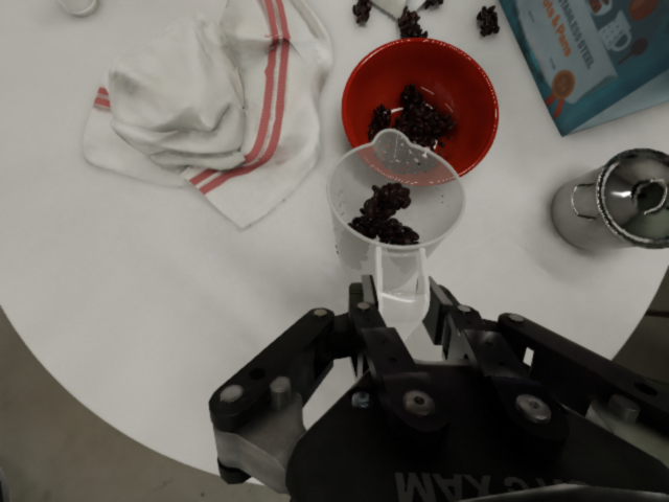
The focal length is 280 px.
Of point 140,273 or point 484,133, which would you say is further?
point 140,273

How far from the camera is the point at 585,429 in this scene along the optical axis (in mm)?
69

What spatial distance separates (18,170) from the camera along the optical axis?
0.340 metres

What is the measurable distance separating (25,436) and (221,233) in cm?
133.1

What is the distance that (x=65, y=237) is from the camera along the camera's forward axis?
1.086ft

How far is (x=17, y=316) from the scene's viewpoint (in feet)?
1.053

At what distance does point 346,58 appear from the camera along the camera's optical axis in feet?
1.174

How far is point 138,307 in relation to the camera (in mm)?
322

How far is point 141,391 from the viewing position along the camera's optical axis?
0.312 metres

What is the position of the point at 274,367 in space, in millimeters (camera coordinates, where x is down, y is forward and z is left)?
(35, 85, 18)

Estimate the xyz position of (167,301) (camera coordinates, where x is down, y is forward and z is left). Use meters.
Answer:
(0.058, 0.323, 0.192)

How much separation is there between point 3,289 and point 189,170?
0.835ft

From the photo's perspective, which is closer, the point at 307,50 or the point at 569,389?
the point at 569,389

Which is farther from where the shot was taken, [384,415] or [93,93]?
[93,93]

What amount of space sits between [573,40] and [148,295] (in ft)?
1.776

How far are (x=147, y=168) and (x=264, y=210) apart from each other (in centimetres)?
15.0

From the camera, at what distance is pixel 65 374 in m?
0.314
